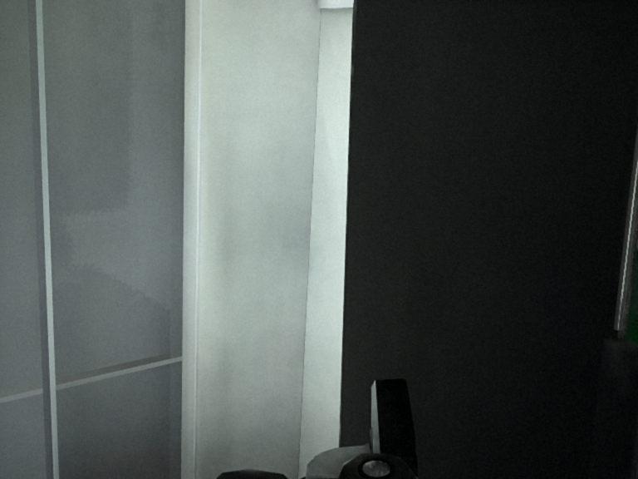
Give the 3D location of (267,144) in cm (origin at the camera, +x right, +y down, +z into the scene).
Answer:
(-3.8, -7.1, 57.2)

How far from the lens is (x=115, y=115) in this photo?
515 mm

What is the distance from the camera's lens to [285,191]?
59.2 centimetres

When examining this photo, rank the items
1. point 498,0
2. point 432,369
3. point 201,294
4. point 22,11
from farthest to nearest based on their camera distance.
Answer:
point 201,294, point 22,11, point 432,369, point 498,0

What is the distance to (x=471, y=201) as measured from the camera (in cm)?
18.0

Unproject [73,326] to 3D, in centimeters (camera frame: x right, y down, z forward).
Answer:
(-17.0, 6.0, 53.0)

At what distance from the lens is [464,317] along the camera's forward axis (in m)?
0.186

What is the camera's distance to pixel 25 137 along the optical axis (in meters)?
0.481

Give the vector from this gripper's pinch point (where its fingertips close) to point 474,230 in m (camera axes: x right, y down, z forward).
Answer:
(-0.003, -0.041, 0.014)

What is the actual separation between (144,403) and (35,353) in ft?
0.323

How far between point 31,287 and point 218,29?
0.214 meters

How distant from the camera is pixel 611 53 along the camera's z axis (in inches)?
5.50

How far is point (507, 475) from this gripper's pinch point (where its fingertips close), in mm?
18

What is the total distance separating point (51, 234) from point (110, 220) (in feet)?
0.136

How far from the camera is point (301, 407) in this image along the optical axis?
654 millimetres

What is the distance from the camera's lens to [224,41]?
53.0 centimetres

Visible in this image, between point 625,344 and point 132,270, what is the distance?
45.0 cm

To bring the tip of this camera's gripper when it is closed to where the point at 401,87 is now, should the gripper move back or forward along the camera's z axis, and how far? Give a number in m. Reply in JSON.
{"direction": "forward", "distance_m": 0.039}

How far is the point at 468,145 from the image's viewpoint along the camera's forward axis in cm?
18.0

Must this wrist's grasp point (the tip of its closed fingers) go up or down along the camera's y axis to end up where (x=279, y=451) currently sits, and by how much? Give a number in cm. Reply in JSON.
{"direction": "down", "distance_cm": 14.1}

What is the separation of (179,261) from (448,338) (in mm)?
403

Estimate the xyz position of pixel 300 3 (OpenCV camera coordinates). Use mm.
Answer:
(-14, -174, 562)

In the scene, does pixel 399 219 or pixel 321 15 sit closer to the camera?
pixel 399 219

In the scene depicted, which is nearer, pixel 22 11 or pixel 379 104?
pixel 379 104

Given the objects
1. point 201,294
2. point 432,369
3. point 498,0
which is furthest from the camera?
point 201,294

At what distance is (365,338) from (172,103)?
0.351 metres

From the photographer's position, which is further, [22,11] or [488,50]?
[22,11]
